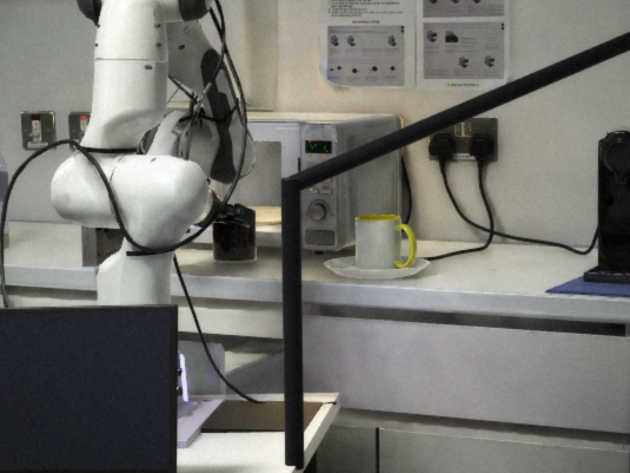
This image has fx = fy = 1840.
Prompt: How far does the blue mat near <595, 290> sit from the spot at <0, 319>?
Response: approximately 107 centimeters

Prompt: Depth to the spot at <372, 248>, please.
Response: approximately 322 centimeters

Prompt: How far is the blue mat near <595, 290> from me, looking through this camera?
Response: approximately 301 centimeters

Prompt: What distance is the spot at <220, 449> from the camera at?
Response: approximately 257 centimeters

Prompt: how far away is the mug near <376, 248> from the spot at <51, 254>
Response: approximately 72 centimeters

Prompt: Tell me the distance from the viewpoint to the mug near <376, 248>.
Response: approximately 322 centimeters

